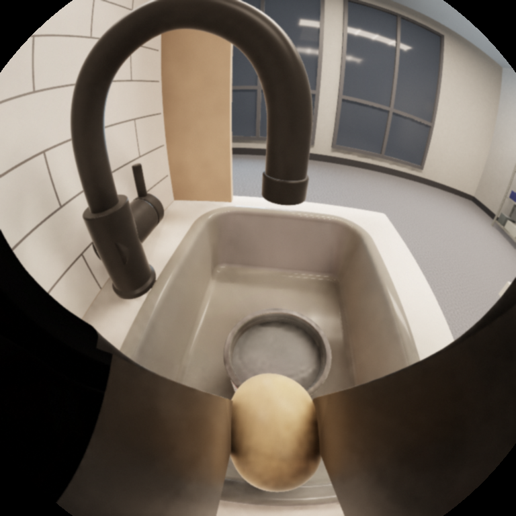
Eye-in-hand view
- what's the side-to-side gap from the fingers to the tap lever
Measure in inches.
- 3.6 inches left
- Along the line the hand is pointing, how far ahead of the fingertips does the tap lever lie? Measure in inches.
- 3.1 inches
